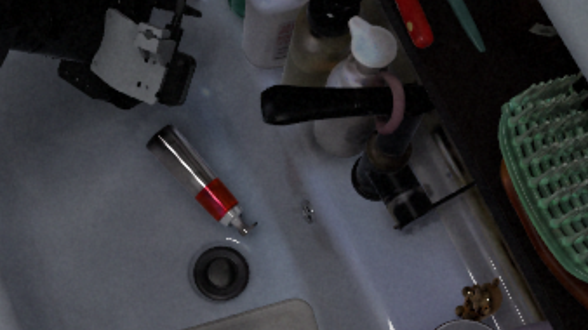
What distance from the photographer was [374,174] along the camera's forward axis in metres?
0.85

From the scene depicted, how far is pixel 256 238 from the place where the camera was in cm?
102.3

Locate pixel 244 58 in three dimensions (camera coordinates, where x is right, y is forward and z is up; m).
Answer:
(-0.053, 0.960, 0.114)

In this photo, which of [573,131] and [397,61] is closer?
[573,131]

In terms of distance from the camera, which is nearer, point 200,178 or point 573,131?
point 573,131

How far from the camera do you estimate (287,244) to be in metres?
1.01

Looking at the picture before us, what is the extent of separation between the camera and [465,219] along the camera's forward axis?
2.881 ft

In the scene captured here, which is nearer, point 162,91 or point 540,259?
point 540,259

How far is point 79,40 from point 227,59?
32.4 centimetres

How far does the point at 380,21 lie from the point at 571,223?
0.45 meters

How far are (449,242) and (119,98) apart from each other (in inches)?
14.24

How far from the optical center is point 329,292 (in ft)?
3.11

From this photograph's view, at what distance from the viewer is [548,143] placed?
54.2 cm

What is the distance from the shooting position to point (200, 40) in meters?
1.03

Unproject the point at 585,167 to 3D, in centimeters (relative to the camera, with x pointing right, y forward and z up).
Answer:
(17.3, 54.2, -0.2)

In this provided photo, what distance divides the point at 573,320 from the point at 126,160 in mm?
629

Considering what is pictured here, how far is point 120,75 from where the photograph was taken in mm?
686

